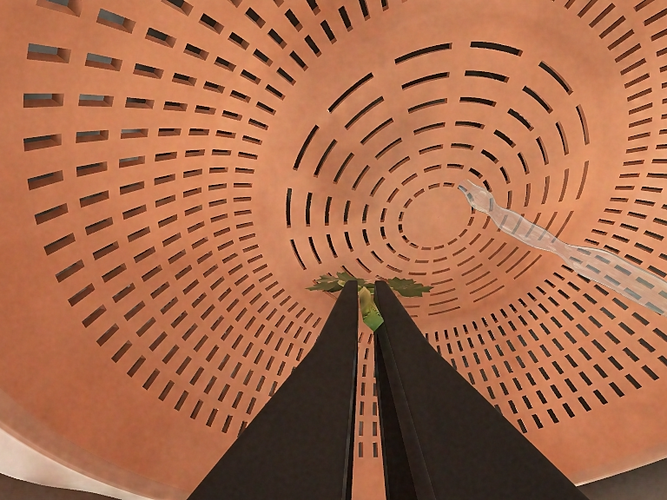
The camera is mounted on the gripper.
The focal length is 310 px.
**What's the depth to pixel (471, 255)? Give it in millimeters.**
171 millimeters.

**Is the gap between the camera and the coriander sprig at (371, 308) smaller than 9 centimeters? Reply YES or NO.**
YES.

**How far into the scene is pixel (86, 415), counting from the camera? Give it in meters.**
0.101 meters.

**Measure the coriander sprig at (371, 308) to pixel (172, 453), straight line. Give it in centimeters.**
11.9 centimeters.

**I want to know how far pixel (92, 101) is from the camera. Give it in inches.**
3.0 inches.

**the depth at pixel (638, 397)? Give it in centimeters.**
15.7 centimeters.

